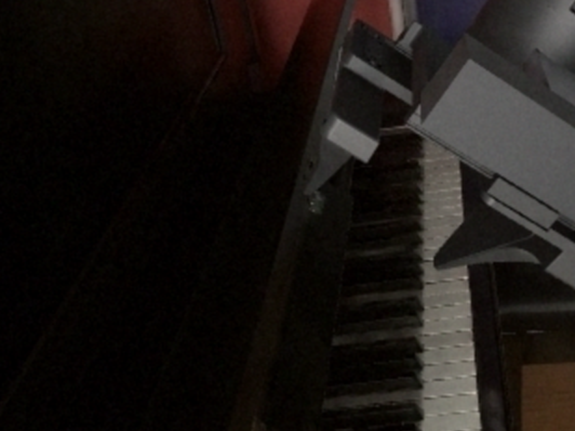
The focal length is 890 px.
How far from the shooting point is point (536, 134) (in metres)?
0.266

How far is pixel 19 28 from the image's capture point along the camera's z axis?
70.7 centimetres

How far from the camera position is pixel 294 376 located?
25.75 inches

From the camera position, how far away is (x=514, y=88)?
261mm

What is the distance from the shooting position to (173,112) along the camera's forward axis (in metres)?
1.039

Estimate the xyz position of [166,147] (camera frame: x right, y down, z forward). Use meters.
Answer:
(-0.126, -0.071, 0.978)

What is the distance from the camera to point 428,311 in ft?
2.911

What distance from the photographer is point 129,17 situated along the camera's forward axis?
3.072 feet

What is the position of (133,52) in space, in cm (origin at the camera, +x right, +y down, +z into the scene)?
(-15.2, -16.2, 93.5)

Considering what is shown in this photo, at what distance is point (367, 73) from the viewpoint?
0.367 m

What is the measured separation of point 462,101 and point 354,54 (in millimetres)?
108

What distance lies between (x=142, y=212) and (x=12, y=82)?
0.221 metres

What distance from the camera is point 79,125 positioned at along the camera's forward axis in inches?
31.03

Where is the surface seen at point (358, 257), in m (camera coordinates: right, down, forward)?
(0.079, 0.047, 0.993)

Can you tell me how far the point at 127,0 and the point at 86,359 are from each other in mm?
393
